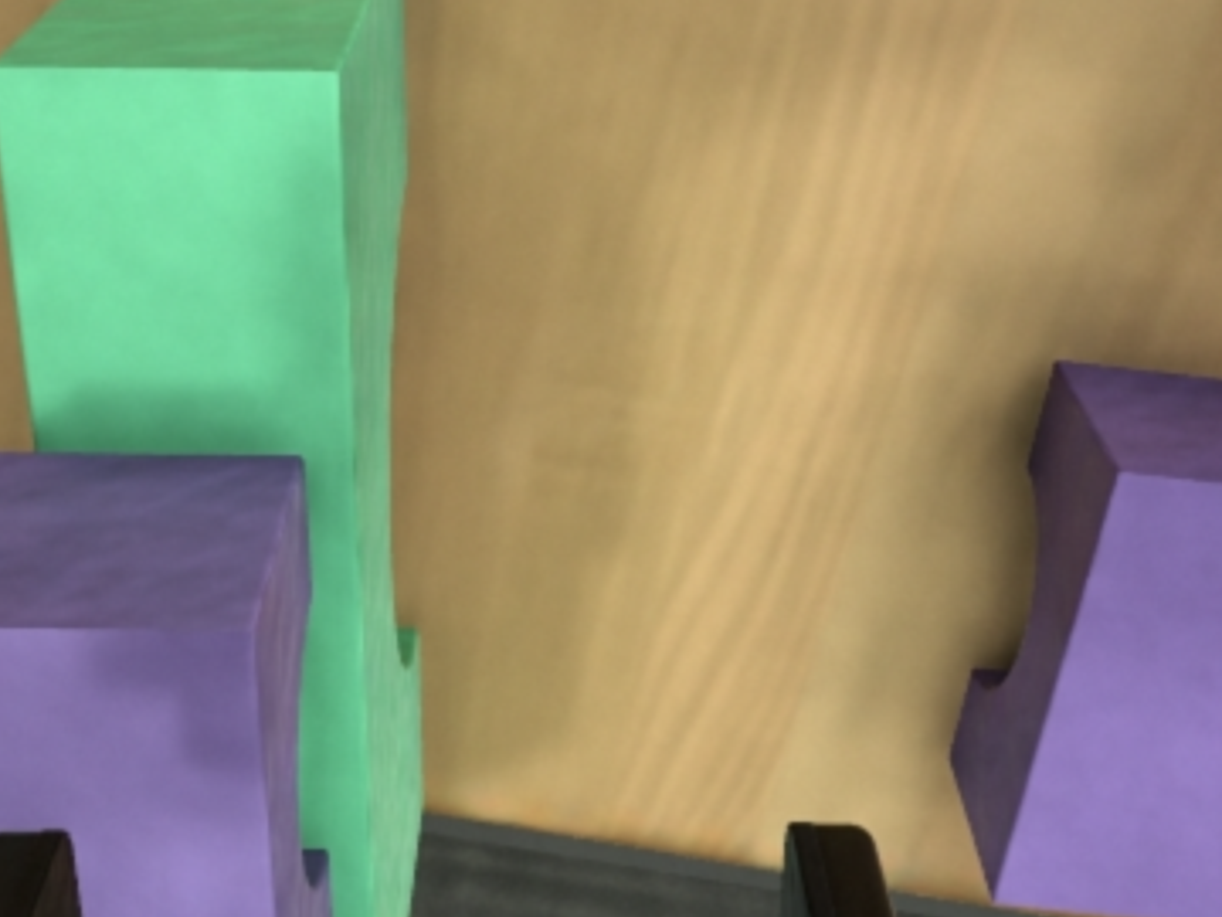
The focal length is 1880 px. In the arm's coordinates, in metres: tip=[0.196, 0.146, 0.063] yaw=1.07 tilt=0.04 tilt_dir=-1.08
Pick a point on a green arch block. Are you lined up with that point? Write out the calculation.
Green arch block: at (188, 56)
Where the gripper would land: (490, 314)
Gap right in the image ≈ -0.028 m
Gap up in the image ≈ 0.057 m
Image right, in the arm's axes = (cos(yaw), sin(yaw)) = (cos(1.07), sin(1.07)) = (0.480, 0.877)
Image up, in the arm's axes = (-sin(yaw), cos(yaw)) = (-0.877, 0.480)
Move = gap right × image right + gap up × image up = -0.028 × (0.480, 0.877) + 0.057 × (-0.877, 0.480) = (-0.063, 0.003) m
Goal = tip + move = (0.196, 0.146) + (-0.063, 0.003) = (0.133, 0.149) m
Length of the move = √((-0.063)² + 0.003²) = 0.063 m
Lined up (within 0.02 m)? 0.063 ≥ 0.02, so no
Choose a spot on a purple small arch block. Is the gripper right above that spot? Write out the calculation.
Purple small arch block: at (1142, 514)
Where the gripper would land: (490, 314)
Gap right in the image ≈ 0.090 m
Gap up in the image ≈ -0.014 m
Image right, in the arm's axes = (cos(yaw), sin(yaw)) = (cos(1.07), sin(1.07)) = (0.480, 0.877)
Image up, in the arm's axes = (-sin(yaw), cos(yaw)) = (-0.877, 0.480)
Move = gap right × image right + gap up × image up = 0.090 × (0.480, 0.877) + (-0.014) × (-0.877, 0.480) = (0.055, 0.072) m
Goal = tip + move = (0.196, 0.146) + (0.055, 0.072) = (0.251, 0.218) m
Length of the move = √(0.055² + 0.072²) = 0.091 m
Lined up (within 0.02 m)? 0.091 ≥ 0.02, so no
